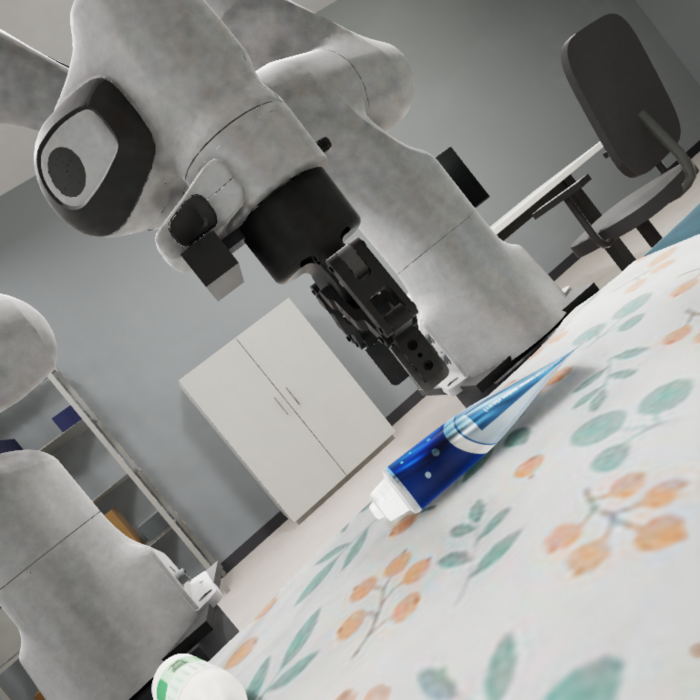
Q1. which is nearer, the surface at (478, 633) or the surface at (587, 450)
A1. The surface at (478, 633).

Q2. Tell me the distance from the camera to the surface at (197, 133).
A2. 36.9 cm.

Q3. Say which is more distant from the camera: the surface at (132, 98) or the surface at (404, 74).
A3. The surface at (404, 74).

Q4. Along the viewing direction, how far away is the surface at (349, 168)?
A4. 58.4 cm.

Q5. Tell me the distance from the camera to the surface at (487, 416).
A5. 40.5 cm.

